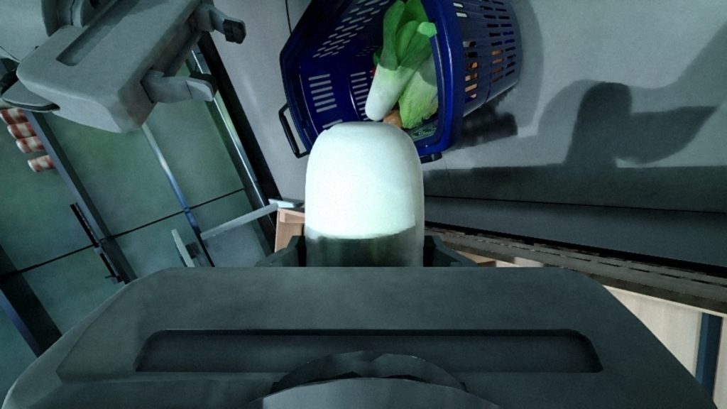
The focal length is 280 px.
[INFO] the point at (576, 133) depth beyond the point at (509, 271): 46.4 cm
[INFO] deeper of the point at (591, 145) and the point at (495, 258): the point at (591, 145)
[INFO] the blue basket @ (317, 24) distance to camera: 52.7 cm
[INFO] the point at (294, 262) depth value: 16.2 cm
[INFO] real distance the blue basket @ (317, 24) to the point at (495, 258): 51.4 cm
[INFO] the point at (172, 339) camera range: 9.5 cm
